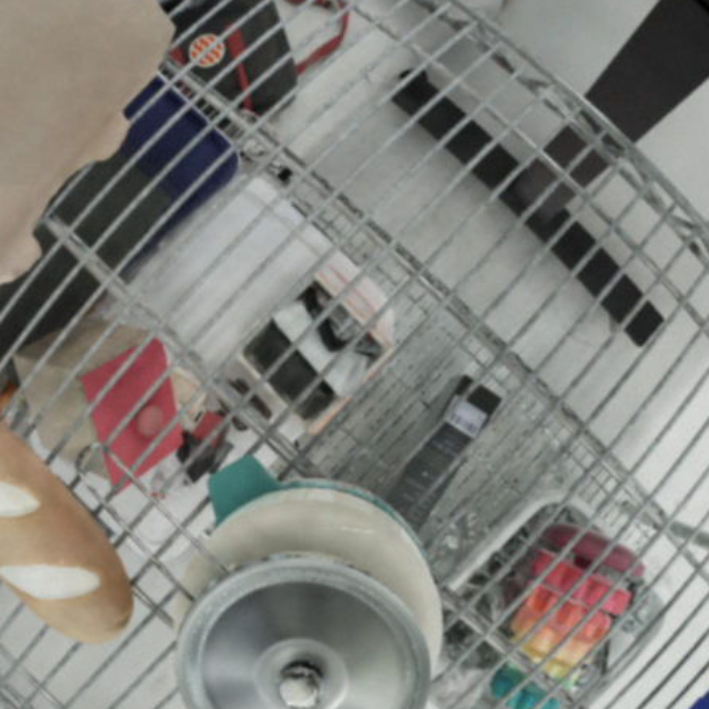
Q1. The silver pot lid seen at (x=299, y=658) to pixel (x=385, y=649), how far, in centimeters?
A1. Best guess: 3.2 centimeters.

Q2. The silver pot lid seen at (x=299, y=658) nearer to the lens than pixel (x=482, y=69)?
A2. yes

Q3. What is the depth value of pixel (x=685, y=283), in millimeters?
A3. Maybe 1032 millimeters.

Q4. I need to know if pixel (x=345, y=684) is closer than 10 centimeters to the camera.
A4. no

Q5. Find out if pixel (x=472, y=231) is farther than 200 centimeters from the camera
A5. no

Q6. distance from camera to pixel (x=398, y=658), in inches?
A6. 7.9 inches from the camera.

